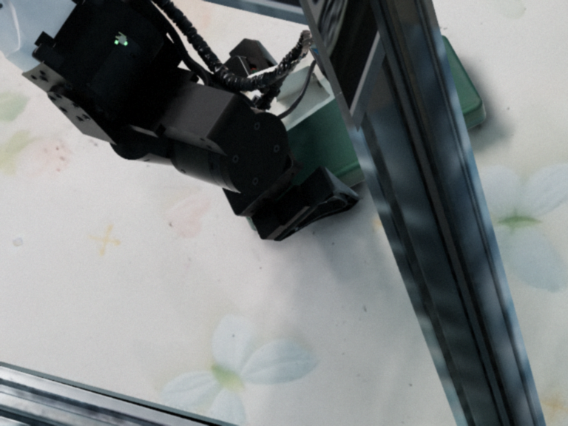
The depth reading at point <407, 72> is 82 centimetres.
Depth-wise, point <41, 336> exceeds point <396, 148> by 80 centimetres.
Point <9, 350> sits 169 centimetres from the camera.
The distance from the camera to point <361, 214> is 168 centimetres.
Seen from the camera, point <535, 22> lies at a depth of 172 centimetres.
